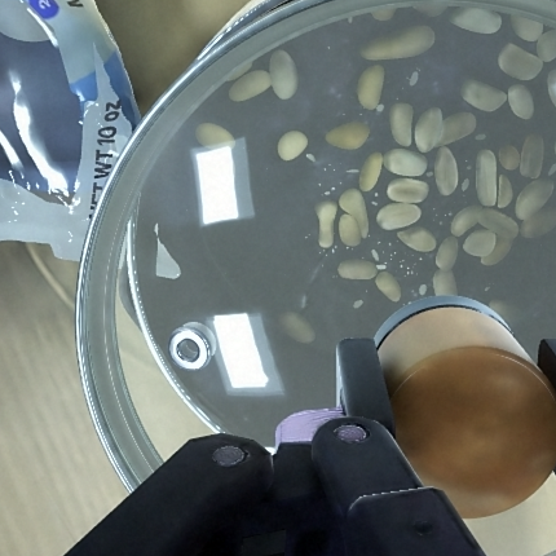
The z-distance from the camera to the spot at (449, 512) is 96mm.
The z-distance from the camera to the spot at (462, 365) is 148mm.
Of the spot at (285, 550) and the spot at (129, 488), the one with the larger depth is the spot at (129, 488).
In camera coordinates, the spot at (411, 347) has a depth of 157mm.
The range from the camera to the spot at (345, 440) is 121mm.
Measured from the camera, the spot at (504, 322) is 177mm away.
The direct distance between the spot at (129, 488) and the spot at (449, 512) works out to 129mm.
The distance separating the spot at (285, 550) and the spot at (345, 440) is roughly 17mm.
